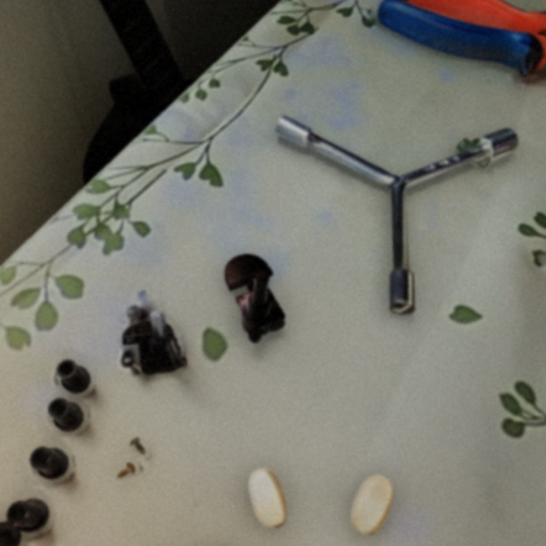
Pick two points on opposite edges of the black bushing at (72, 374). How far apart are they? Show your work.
True size ~ 1.5 cm
Edge pixels: (59, 362), (86, 388)
Size in the image = sqrt((86 - 59)**2 + (388 - 362)**2) = 37 px
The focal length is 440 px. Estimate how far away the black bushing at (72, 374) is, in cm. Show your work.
Distance from the camera = focal length * true size / size in the image = 440 * 1.5 / 37 = 17.8 cm
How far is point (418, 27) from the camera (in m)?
0.271
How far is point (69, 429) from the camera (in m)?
0.171
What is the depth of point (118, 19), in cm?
45.3
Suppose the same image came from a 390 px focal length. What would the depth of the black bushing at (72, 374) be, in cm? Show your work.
Distance from the camera = focal length * true size / size in the image = 390 * 1.5 / 37 = 15.8 cm
